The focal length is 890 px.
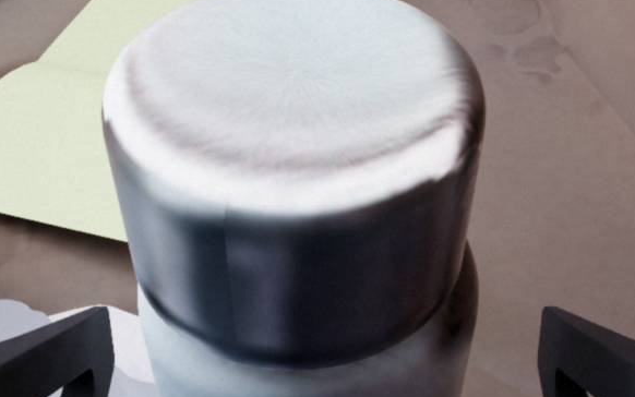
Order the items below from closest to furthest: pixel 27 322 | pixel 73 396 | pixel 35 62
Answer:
pixel 73 396
pixel 27 322
pixel 35 62

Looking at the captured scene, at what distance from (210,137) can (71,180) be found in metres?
0.273

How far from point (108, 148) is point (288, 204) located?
31 millimetres

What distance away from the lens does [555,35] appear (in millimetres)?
451

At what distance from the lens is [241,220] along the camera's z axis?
118 mm

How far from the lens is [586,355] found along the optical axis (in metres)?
0.150

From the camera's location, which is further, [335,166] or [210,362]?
[210,362]

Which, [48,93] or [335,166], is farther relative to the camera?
[48,93]

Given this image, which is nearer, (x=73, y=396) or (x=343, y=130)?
(x=343, y=130)

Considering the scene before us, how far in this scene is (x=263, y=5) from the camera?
0.489 ft

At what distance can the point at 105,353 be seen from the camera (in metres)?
0.181

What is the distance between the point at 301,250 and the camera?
120mm

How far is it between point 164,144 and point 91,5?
0.392 m

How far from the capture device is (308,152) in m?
0.124

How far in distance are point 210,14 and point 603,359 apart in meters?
0.085

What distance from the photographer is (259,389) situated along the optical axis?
146mm

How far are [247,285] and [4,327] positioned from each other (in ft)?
0.779

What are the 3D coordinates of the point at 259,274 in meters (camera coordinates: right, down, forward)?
(-0.008, 0.011, 0.124)

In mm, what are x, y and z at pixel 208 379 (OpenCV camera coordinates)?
(-18, 30, 148)

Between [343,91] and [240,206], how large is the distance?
1.05 inches

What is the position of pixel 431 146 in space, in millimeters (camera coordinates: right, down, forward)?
(16, -7, 125)

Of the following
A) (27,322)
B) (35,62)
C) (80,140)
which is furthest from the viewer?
(35,62)

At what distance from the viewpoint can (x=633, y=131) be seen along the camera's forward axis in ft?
1.314
